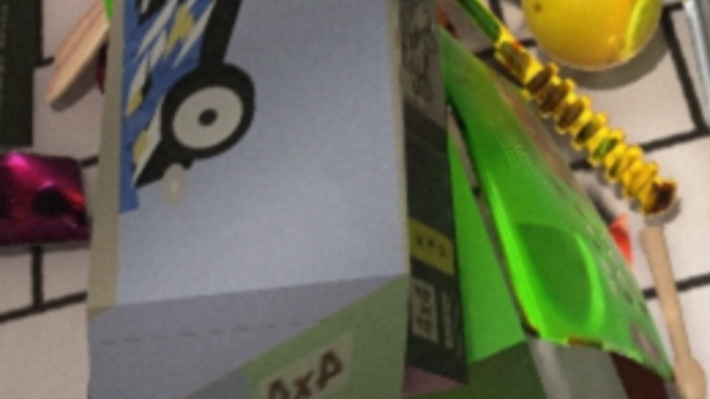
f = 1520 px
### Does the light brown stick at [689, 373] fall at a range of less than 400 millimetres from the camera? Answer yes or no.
no

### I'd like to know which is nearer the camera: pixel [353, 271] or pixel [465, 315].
pixel [353, 271]

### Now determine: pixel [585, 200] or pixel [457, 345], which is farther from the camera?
pixel [585, 200]

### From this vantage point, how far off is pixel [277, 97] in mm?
around 468 millimetres

